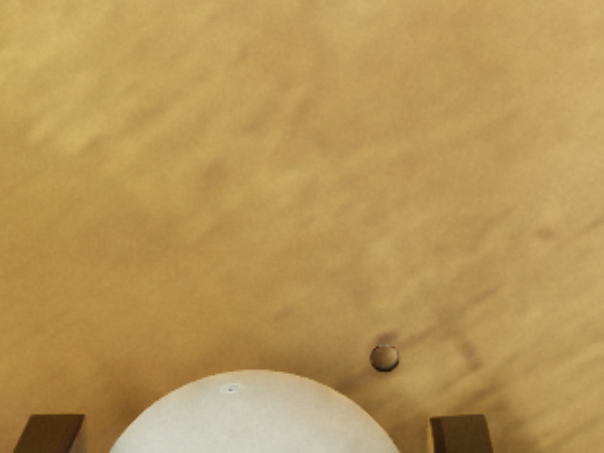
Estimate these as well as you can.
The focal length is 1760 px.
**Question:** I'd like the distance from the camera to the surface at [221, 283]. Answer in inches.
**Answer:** 9.7 in

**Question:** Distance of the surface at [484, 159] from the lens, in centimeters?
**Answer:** 24.1 cm

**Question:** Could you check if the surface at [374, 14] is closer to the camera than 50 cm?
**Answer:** yes

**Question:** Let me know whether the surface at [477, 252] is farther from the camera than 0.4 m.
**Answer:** no

